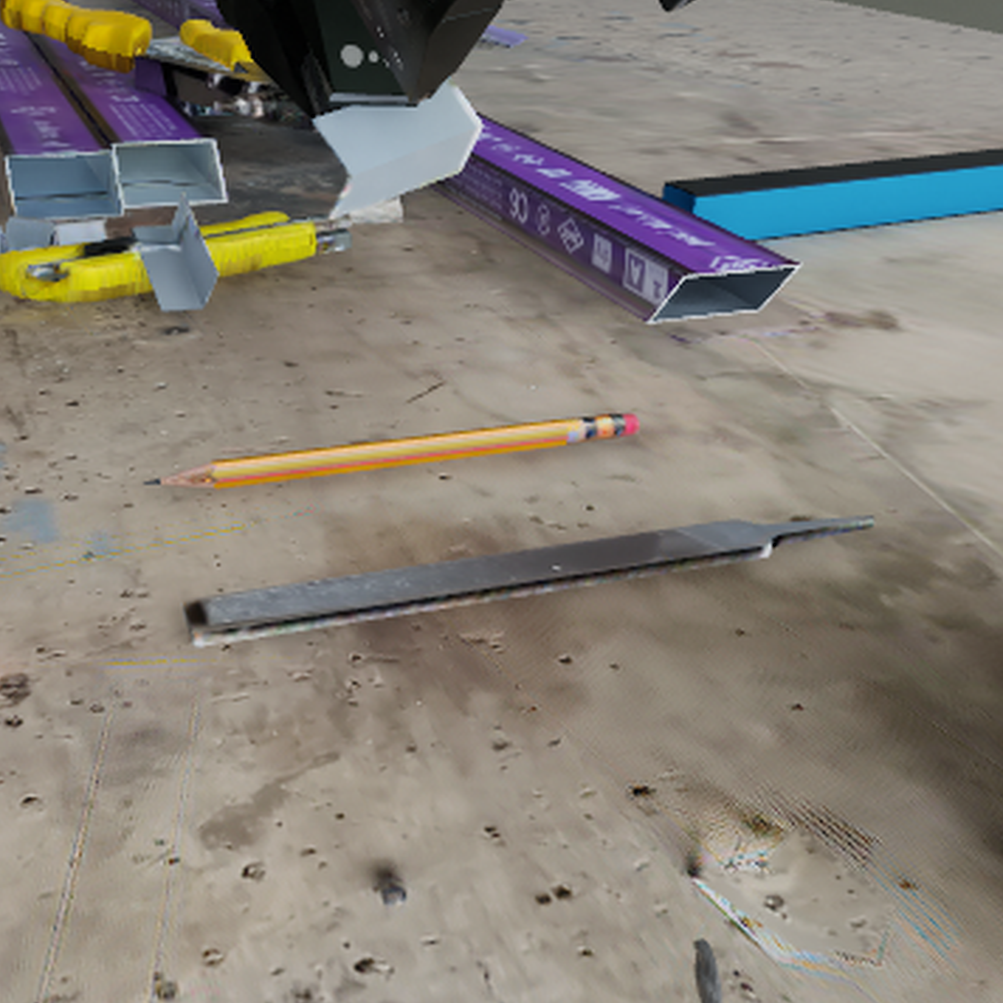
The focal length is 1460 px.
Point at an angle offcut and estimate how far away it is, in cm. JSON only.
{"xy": [387, 167], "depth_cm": 36.6}
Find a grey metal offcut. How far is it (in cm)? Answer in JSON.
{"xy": [162, 254], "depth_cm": 58.4}
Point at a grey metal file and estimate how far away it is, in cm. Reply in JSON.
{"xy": [409, 595], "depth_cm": 35.9}
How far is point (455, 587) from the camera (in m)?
0.364
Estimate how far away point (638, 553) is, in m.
0.383
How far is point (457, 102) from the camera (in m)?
0.386
